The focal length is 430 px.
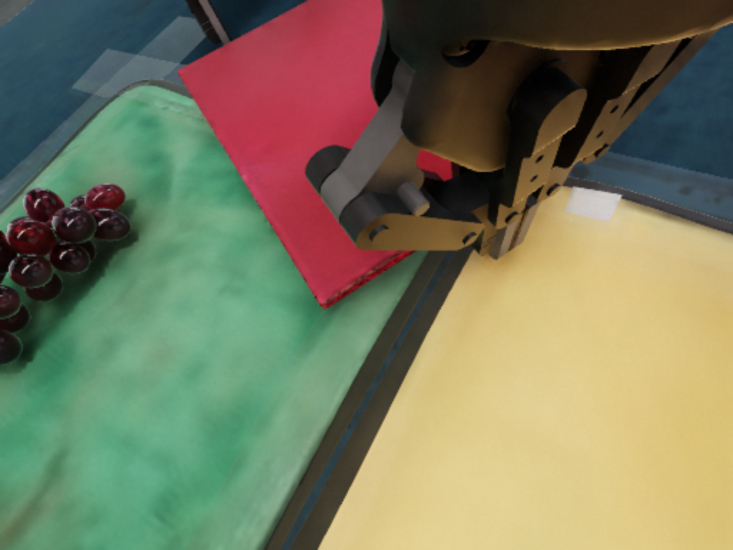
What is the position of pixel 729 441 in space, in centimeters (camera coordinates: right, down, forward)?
(11.8, 5.4, 13.9)

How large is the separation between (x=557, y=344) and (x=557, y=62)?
112mm

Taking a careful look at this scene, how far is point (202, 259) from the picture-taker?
22.4cm

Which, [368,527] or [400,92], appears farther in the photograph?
[368,527]

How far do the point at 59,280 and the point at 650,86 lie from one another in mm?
275

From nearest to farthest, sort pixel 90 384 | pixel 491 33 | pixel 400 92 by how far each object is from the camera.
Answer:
pixel 491 33 → pixel 400 92 → pixel 90 384

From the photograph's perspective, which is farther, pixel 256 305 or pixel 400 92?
pixel 256 305

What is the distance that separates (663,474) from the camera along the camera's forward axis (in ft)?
0.46

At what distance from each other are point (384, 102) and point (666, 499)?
14.8 cm

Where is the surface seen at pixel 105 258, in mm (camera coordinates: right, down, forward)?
(-147, -9, 240)

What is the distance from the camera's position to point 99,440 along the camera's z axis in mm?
188

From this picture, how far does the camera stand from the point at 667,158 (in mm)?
198

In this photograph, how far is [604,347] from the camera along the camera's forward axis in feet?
0.53

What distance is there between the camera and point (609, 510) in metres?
0.14

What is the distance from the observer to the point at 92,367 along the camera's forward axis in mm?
207

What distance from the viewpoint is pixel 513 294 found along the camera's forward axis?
0.585 ft

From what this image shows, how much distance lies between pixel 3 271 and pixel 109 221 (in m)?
0.05

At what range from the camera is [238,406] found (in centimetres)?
18.2

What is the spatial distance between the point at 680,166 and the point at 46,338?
0.32 meters

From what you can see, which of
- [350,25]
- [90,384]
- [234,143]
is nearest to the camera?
[90,384]

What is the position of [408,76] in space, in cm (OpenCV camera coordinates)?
(0.8, -3.9, 8.3)

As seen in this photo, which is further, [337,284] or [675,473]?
[337,284]

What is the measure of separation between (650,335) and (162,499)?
7.82 inches
